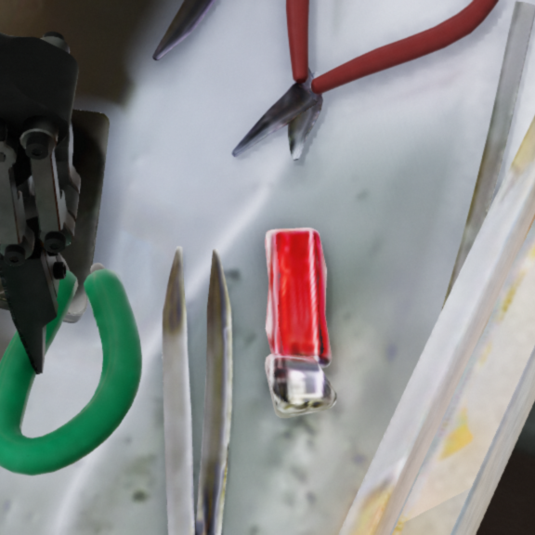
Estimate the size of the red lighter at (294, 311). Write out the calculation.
Real span ≈ 7.5 cm
Edges: (288, 228), (303, 415)
Span in the image = √((303 - 288)² + (415 - 228)²) = 188 px
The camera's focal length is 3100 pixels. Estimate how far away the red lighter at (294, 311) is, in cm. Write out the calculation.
Distance = focal length × real span / span in the image = 3100 × 7.5 / 188 = 123.7 cm
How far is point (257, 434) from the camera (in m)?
1.19
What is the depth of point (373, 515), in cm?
108.1
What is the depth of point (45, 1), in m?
1.25
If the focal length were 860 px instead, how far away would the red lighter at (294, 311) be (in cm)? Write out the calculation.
Distance = focal length × real span / span in the image = 860 × 7.5 / 188 = 34.3 cm
